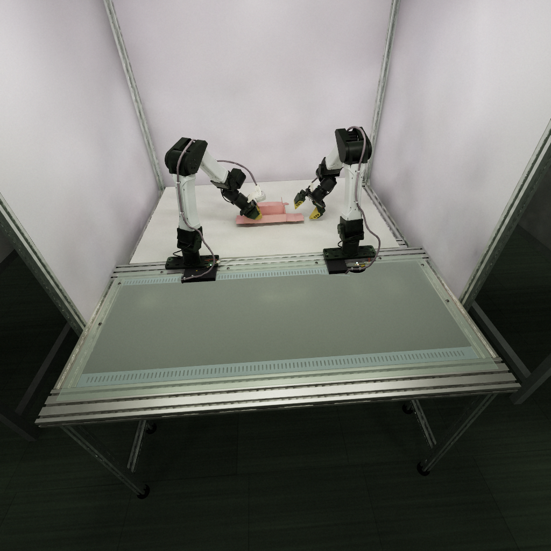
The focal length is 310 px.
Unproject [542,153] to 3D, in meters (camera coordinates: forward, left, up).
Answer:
(0.699, -0.608, 0.279)

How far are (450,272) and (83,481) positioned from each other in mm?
1739

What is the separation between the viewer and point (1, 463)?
1.41m

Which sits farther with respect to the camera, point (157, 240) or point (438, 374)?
point (157, 240)

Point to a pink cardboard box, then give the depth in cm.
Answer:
(278,215), 137.5 cm

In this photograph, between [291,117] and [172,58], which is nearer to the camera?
[172,58]

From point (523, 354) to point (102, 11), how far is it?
2664 mm

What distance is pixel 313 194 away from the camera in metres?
1.34

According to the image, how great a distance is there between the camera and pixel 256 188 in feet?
4.26

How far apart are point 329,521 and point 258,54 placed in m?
2.03

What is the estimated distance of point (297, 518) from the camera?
1220mm

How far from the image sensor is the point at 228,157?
1718 millimetres

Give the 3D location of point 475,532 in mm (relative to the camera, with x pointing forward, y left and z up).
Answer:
(1172, -765, -985)

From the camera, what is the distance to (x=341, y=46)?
1.42 meters

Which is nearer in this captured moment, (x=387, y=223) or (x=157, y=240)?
(x=157, y=240)

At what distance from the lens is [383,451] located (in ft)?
4.58

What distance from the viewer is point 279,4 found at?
130.9 cm

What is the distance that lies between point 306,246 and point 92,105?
0.96 meters
